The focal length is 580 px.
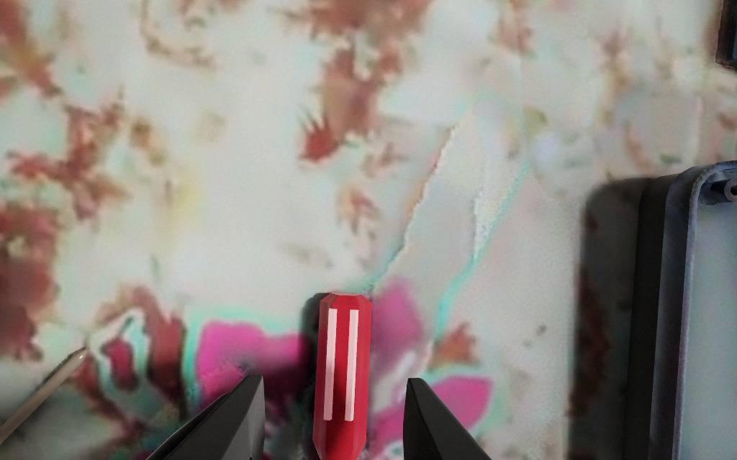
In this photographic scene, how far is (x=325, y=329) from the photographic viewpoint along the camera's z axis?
138 millimetres

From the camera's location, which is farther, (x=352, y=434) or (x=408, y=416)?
(x=352, y=434)

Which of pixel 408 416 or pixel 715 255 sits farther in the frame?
pixel 715 255

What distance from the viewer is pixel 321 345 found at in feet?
0.46

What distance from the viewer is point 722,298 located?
13.0 cm

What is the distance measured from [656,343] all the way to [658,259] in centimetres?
2.0

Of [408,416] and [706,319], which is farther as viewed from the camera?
[706,319]

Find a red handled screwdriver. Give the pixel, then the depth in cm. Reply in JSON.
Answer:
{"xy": [351, 332], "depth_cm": 13.5}

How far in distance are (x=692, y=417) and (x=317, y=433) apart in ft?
0.28

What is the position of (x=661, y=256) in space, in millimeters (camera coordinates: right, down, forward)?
(70, 6, 137)

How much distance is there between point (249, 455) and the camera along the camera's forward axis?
94 millimetres

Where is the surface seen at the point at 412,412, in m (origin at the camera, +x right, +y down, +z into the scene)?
(0.008, 0.032, 0.100)

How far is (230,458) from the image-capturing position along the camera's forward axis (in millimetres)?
81

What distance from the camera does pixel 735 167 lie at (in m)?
0.13

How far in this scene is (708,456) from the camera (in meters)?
0.13

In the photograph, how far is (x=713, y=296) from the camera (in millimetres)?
130

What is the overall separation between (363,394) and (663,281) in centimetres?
7.5
